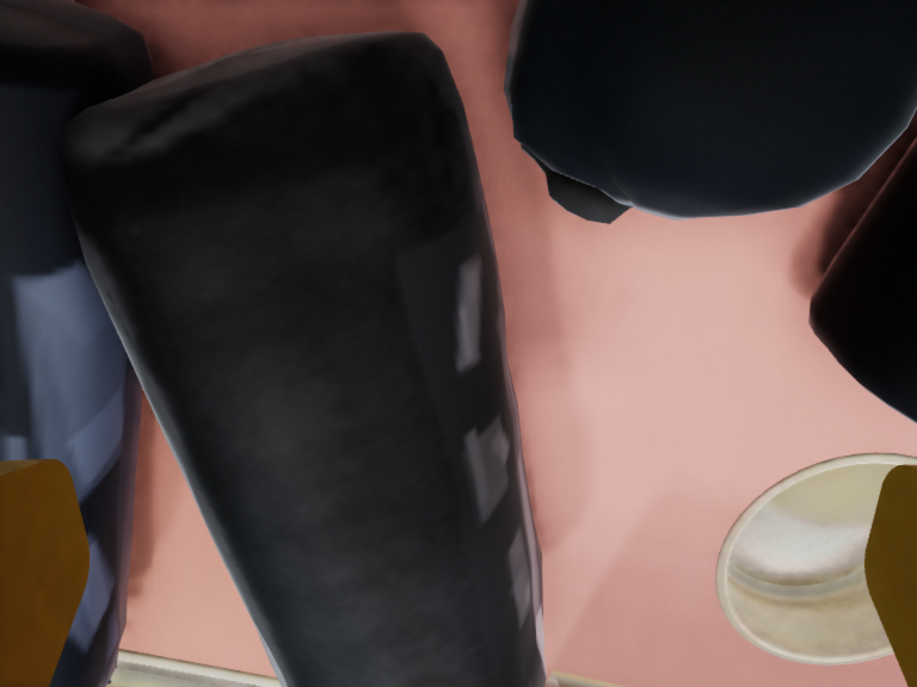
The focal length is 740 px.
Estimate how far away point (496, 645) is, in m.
0.168
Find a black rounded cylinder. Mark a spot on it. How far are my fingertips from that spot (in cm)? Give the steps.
Where the fingertips would meet: at (476, 526), depth: about 7.7 cm
Black rounded cylinder: at (215, 196), depth: about 12.2 cm
Ahead = object depth - fingertip depth = 12.2 - 7.7 = 4.5 cm
Right of the fingertips: about -4.2 cm
Down from the fingertips: about -4.4 cm
Straight-line distance = sqrt(ahead^2 + right^2 + down^2) = sqrt(4.5^2 + (-4.2)^2 + (-4.4)^2) = 7.6 cm
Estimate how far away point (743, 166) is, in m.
0.121
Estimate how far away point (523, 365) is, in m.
0.191
